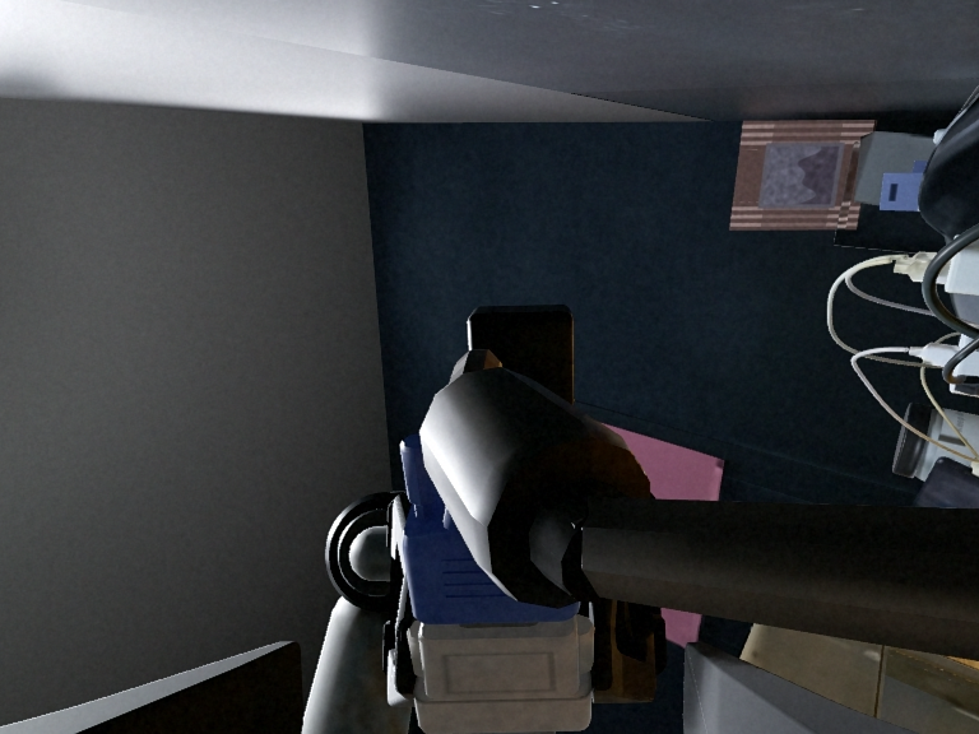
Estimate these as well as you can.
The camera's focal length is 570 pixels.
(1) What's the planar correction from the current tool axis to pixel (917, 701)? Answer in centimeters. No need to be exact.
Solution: right: 17; down: 12
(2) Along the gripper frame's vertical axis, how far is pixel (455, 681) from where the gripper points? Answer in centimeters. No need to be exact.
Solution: down: 2
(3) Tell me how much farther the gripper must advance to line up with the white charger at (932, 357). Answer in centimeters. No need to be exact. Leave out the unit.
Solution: 29
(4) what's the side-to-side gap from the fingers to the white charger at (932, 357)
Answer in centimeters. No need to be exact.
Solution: right: 26
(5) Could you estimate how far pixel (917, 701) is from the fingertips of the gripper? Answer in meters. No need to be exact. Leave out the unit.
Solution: 0.26
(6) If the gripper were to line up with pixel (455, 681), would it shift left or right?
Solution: left
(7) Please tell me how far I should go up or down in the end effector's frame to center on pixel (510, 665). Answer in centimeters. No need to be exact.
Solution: down: 2
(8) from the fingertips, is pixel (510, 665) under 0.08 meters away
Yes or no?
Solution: yes
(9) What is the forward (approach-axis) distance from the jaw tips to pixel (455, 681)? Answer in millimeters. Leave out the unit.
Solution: 32
